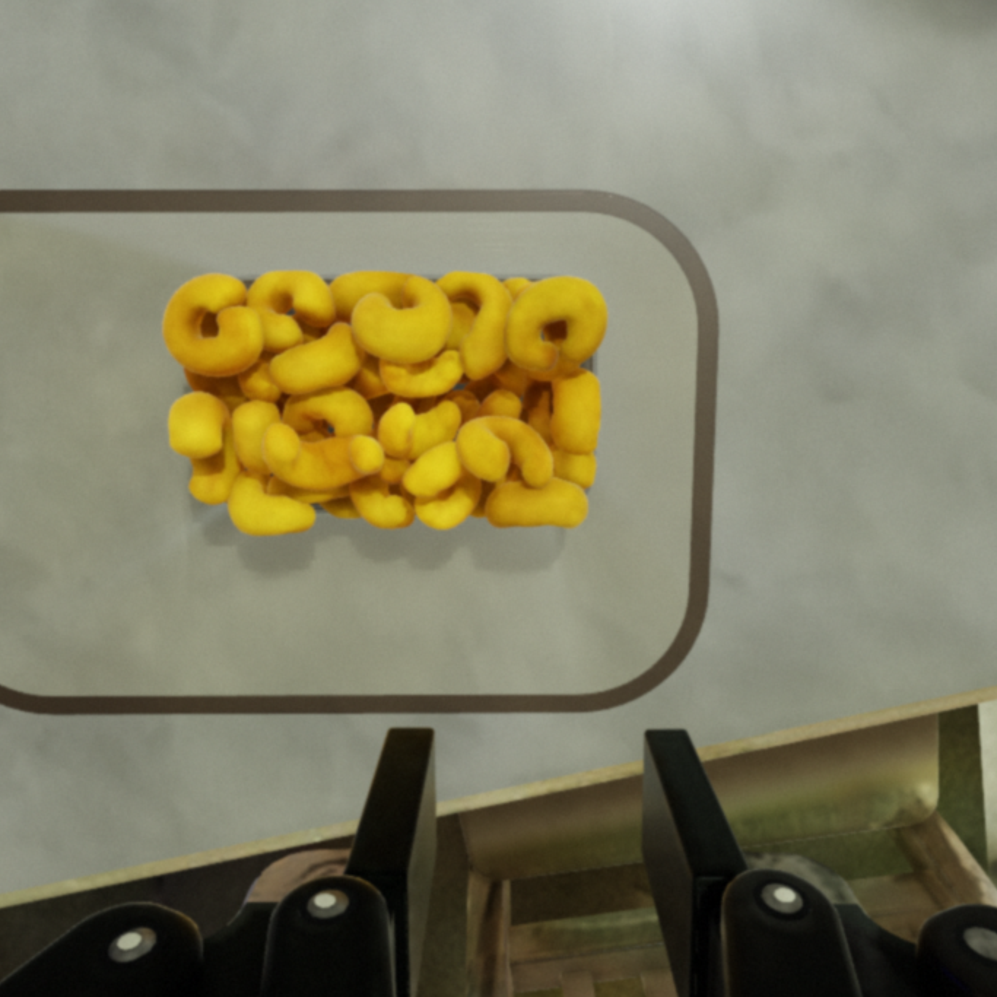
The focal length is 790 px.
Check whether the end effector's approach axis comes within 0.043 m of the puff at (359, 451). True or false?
false
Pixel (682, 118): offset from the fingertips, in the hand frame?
0.056 m right, then 0.151 m up, then 0.181 m forward
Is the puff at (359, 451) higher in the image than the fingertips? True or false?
true
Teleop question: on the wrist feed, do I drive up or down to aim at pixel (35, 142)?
up
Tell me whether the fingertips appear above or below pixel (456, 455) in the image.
below
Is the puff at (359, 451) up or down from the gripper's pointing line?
up
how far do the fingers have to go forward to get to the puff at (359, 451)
roughly 0.128 m
